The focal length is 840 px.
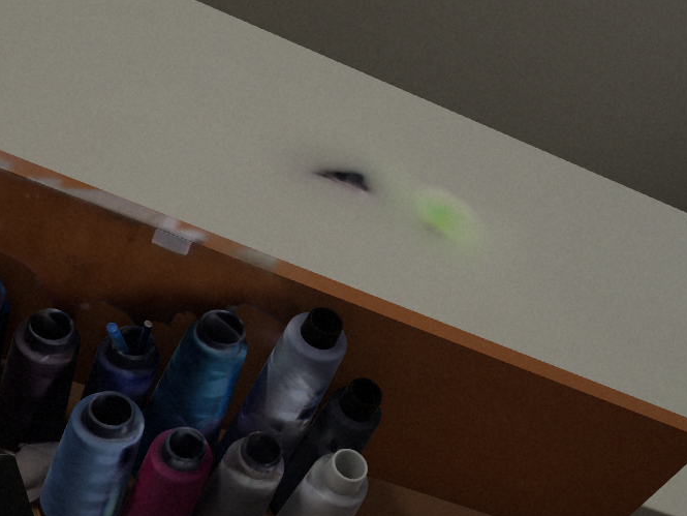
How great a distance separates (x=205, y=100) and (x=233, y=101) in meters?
0.037

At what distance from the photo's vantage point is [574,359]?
917mm

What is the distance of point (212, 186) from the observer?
2.944 ft

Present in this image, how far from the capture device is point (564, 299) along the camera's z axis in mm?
991

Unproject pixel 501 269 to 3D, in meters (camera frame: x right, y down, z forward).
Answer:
(0.187, 0.013, 0.987)

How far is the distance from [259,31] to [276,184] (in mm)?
329

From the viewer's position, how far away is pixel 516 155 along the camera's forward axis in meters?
1.201

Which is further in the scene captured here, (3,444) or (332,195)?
(332,195)

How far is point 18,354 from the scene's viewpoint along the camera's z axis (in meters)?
0.594

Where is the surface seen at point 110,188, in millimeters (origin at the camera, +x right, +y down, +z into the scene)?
(-225, -67, 838)

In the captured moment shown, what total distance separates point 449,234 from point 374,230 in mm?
104

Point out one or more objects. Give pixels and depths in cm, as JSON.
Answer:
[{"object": "white thread cone", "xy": [330, 491], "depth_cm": 60.0}, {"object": "light blue thread cone", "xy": [101, 461], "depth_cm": 57.3}, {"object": "pink thread cone", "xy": [166, 488], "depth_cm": 56.9}]

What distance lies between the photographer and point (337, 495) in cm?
60.0

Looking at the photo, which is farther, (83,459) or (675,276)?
(675,276)

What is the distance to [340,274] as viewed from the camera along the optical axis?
0.873 metres

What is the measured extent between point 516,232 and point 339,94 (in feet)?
0.986

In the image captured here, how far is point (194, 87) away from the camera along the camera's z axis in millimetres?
1016
